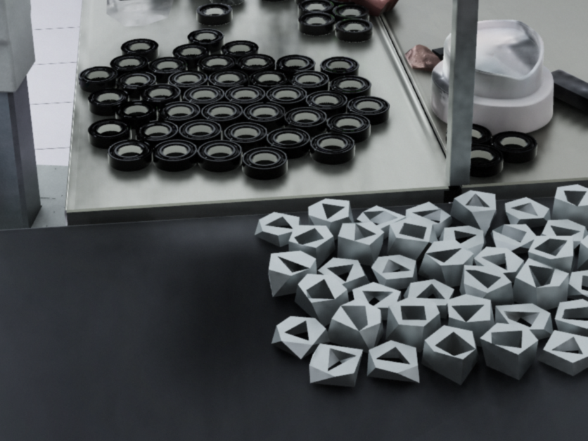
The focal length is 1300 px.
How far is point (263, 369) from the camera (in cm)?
166.4
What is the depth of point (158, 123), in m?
2.21
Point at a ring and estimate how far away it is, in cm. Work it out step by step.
Location: (336, 154)
Endpoints: (309, 148), (354, 148)
Apparent size = 354 - 309 = 45 px
True size ≈ 7.2 cm
Depth = focal length × true size / apparent size = 1300 × 7.2 / 45 = 208.0 cm
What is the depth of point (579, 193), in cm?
195.7
